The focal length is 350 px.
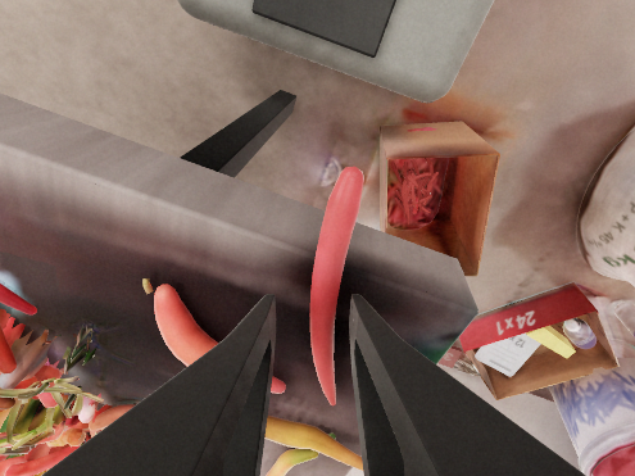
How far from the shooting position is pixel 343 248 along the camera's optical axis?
101mm

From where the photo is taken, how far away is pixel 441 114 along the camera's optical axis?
2.467ft

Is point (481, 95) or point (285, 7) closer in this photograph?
point (285, 7)

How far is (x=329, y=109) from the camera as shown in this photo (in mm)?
772

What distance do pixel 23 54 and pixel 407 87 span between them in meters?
0.863

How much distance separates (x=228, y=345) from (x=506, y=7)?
0.816 metres

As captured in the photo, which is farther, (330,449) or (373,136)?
(373,136)

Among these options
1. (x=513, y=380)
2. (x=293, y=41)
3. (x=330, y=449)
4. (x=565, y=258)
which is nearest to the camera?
(x=330, y=449)

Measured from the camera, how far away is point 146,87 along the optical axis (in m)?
0.790

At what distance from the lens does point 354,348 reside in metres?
0.106

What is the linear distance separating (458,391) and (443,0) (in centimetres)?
58.5

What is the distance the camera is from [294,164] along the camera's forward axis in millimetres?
845

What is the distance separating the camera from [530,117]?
73.6 cm

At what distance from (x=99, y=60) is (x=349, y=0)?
0.604 m

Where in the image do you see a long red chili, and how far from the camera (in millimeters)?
(327,257), 102 millimeters

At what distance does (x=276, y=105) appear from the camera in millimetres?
629

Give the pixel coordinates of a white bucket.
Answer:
(611, 403)

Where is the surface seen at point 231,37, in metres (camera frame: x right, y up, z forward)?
(-0.180, 0.418, 0.720)

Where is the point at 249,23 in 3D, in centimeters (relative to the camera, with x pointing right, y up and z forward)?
(-10.6, 33.3, 53.6)
